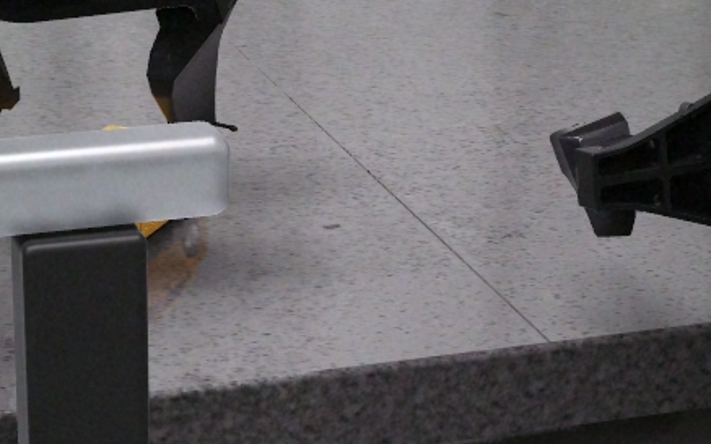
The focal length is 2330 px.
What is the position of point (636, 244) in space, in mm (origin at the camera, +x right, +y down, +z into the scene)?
(121, 10, 1006)

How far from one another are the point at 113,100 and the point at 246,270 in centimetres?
24.0

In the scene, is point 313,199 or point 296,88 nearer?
point 313,199

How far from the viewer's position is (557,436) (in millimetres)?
956

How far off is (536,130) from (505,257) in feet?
0.566

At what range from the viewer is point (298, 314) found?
0.925 meters

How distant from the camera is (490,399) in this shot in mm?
902

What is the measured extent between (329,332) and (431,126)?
263 millimetres

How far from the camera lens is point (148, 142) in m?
0.661

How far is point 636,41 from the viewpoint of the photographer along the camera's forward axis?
4.259 ft

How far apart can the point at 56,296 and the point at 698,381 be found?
356 millimetres

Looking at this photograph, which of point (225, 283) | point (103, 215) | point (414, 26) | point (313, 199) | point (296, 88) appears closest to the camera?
point (103, 215)

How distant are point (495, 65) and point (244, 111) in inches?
6.16

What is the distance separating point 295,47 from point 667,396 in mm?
412

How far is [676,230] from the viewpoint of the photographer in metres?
1.023

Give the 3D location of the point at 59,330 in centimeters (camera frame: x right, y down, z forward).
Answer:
(-8.4, 3.1, 66.1)

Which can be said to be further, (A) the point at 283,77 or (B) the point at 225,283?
(A) the point at 283,77

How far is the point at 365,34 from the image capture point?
4.264ft

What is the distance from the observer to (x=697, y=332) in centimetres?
92.4

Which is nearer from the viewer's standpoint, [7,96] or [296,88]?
[7,96]

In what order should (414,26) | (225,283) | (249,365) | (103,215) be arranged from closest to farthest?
(103,215)
(249,365)
(225,283)
(414,26)

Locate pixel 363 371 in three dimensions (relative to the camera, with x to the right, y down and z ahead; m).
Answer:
(0.003, 0.056, 0.879)

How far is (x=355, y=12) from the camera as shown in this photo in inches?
52.87
